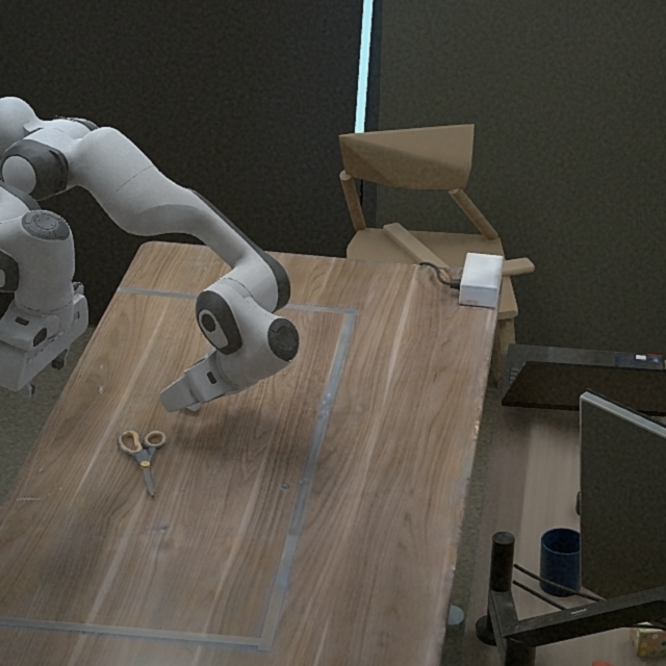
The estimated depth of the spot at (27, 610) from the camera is two hundred ninety-four centimetres.
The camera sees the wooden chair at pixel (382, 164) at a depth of four hundred seventy centimetres.
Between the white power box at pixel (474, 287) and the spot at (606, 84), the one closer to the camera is the white power box at pixel (474, 287).
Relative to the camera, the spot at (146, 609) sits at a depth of two hundred ninety-four centimetres.
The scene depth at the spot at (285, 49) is four hundred ninety-eight centimetres.
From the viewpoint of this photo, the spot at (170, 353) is three hundred sixty-one centimetres away.
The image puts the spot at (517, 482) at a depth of three hundred fifty-five centimetres.
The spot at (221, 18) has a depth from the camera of four hundred ninety-seven centimetres.
